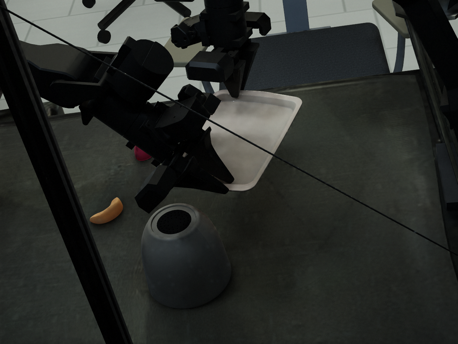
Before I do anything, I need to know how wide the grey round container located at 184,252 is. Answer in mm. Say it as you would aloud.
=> one hundred sixteen millimetres
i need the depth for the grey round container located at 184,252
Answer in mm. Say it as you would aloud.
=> one thousand fifty-five millimetres
